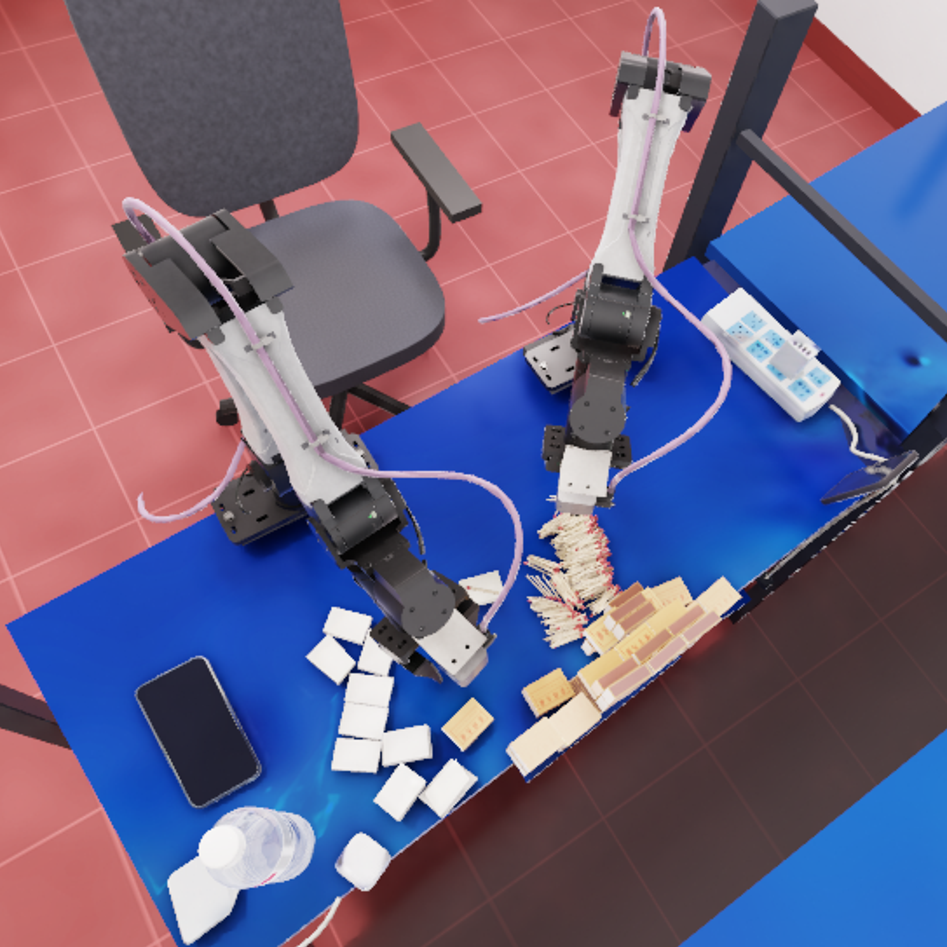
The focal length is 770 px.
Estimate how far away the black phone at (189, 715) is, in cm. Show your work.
True size ≈ 15.9 cm
Endpoints: (167, 671), (229, 793)
Size in pixels = √((229 − 167)² + (793 − 671)²) = 137 px
Distance = focal length × true size / size in pixels = 770 × 15.9 / 137 = 89.4 cm
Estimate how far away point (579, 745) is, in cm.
181.3
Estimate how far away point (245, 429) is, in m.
0.820
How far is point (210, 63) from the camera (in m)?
1.418
